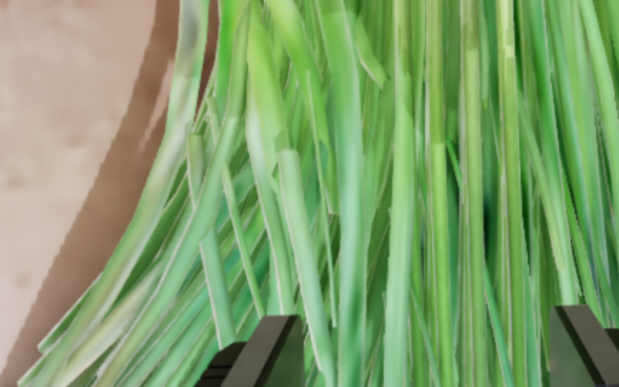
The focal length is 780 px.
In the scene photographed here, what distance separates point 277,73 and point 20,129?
12.0cm

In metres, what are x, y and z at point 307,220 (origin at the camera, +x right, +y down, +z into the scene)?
(0.000, 0.007, 0.225)

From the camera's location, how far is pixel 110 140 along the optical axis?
0.298 m

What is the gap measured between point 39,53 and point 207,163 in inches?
3.80

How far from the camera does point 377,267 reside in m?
0.240

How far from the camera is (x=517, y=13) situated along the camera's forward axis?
0.206 meters

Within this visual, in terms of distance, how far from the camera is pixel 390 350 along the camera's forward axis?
223 mm

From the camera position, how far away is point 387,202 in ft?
0.764

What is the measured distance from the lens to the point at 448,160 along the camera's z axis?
0.214 metres

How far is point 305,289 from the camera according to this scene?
230 mm

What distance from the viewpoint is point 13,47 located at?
29.7cm

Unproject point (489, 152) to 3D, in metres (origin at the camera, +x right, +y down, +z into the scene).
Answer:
(0.051, -0.012, 0.214)

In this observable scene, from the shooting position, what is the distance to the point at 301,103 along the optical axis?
0.747 ft

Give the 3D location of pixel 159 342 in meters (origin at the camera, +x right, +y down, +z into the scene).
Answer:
(-0.045, 0.046, 0.263)
